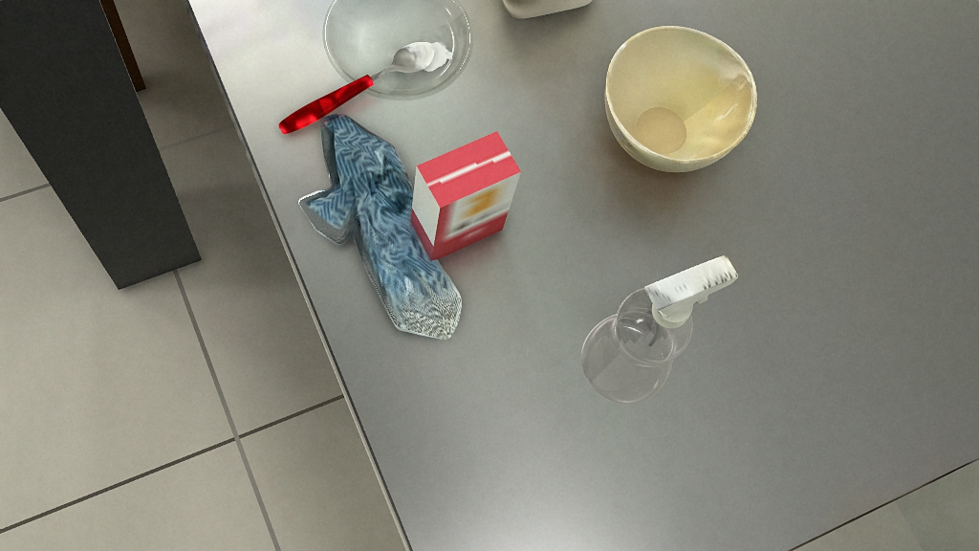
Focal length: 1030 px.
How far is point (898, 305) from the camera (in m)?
0.98
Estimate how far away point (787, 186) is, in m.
1.02
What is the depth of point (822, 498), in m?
0.91
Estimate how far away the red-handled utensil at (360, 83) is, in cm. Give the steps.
Real size: about 16.9 cm
Opposite edges: (278, 124), (433, 47)
Size in the image = sqrt((433 - 278)^2 + (124 - 47)^2) = 173 px
Depth = focal length * real size / size in the image = 1030 * 16.9 / 173 = 100.6 cm
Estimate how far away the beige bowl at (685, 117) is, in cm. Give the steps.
Real size: about 14.4 cm
Opposite edges: (605, 99), (756, 99)
Size in the image = 756 - 605 = 151 px
Depth = focal length * real size / size in the image = 1030 * 14.4 / 151 = 98.2 cm
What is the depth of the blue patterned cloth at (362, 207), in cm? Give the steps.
Real size: about 23.2 cm
Opposite edges: (319, 121), (427, 336)
Size in the image = sqrt((427 - 319)^2 + (336 - 121)^2) = 241 px
Depth = focal length * real size / size in the image = 1030 * 23.2 / 241 = 99.2 cm
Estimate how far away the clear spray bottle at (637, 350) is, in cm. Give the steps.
Real size: about 7.5 cm
Opposite edges: (595, 325), (670, 370)
Size in the image = sqrt((670 - 595)^2 + (370 - 325)^2) = 87 px
Depth = focal length * real size / size in the image = 1030 * 7.5 / 87 = 88.8 cm
